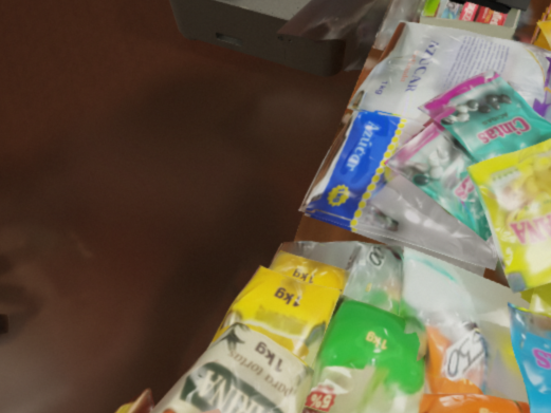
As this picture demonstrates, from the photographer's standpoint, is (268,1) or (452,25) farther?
(268,1)

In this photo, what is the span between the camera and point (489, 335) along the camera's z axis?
21.49 inches

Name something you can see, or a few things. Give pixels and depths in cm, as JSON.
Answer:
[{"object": "teal pink candy bag", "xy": [424, 168], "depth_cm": 57.0}]

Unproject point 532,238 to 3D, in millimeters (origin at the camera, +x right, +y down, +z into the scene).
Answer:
(263, 33, 530)

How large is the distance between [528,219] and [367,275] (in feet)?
0.573

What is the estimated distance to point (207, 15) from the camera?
1354mm

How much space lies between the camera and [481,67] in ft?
2.090

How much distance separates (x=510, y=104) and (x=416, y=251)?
19.8cm

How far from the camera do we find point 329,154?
633mm

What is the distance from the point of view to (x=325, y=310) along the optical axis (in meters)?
0.506

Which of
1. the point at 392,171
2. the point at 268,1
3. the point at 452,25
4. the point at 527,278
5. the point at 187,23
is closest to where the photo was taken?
the point at 527,278

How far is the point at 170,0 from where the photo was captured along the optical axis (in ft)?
4.477

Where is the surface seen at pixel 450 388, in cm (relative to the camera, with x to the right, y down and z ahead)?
(17.7, 18.4, 51.8)

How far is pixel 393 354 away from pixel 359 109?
306mm

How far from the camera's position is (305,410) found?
471 mm

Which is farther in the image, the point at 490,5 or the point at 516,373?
the point at 490,5

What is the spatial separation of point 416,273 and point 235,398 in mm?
267

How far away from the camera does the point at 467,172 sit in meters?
0.556
